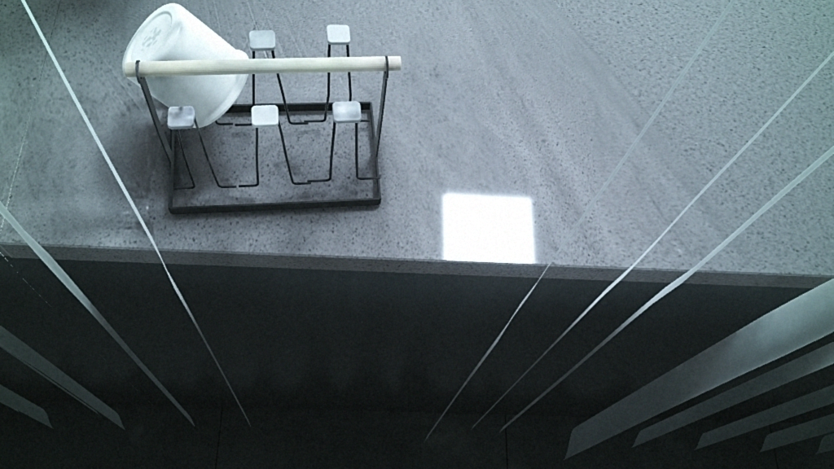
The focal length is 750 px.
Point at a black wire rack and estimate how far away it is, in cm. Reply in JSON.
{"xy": [270, 111], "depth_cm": 69.2}
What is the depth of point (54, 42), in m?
0.880
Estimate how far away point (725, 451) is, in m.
1.640
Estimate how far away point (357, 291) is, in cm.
92.3
